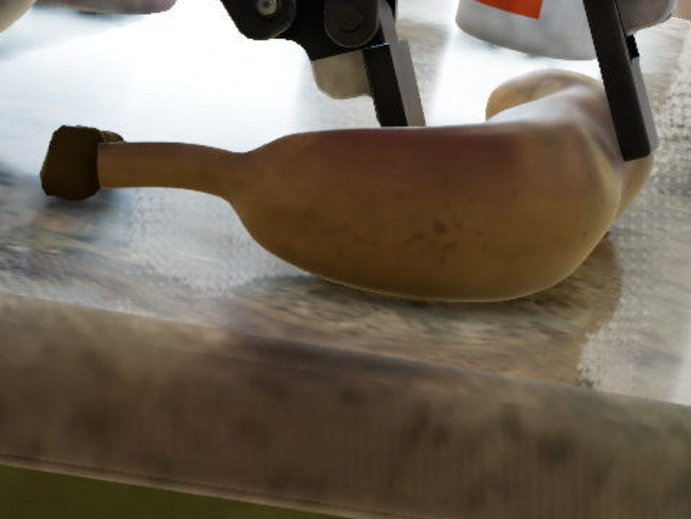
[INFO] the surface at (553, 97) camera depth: 59.5 centimetres
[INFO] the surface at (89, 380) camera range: 47.3 centimetres
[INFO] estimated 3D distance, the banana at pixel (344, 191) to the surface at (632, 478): 8.1 centimetres
